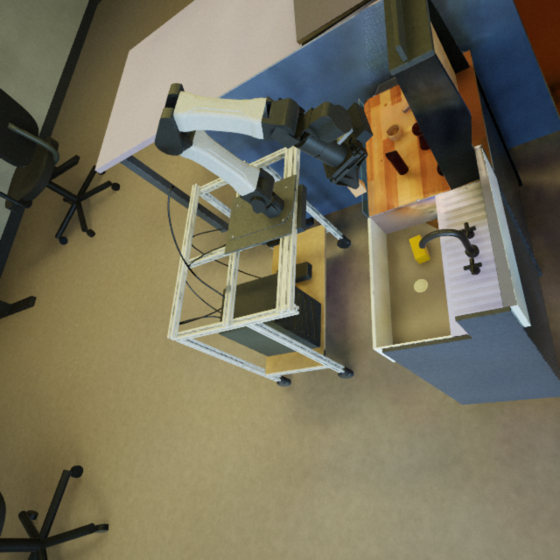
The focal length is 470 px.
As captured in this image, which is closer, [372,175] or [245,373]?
[372,175]

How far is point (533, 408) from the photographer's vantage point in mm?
1264

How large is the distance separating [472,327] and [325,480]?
0.916 m

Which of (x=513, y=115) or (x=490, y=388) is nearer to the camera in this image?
(x=490, y=388)

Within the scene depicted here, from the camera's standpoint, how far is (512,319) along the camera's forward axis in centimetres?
80.2

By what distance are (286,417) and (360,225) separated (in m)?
0.791

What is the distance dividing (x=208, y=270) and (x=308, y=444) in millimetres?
1036

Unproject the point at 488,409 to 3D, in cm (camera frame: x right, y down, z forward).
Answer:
(58.7, 36.3, 132.9)

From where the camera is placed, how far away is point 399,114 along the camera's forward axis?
1.235 metres

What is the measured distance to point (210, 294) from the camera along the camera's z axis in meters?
2.251

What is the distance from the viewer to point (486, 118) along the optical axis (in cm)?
119.7

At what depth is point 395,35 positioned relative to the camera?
75.7 centimetres

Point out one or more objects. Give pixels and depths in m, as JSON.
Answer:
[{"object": "yellow block", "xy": [424, 256], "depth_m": 1.103}]

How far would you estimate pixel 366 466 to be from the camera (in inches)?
57.94

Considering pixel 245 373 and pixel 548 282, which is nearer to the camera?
pixel 548 282

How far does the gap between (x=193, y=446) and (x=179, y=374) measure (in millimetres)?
354

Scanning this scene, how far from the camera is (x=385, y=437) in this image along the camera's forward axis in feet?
4.832

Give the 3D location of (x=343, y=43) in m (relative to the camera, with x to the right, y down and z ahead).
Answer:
(0.171, -0.637, 1.272)
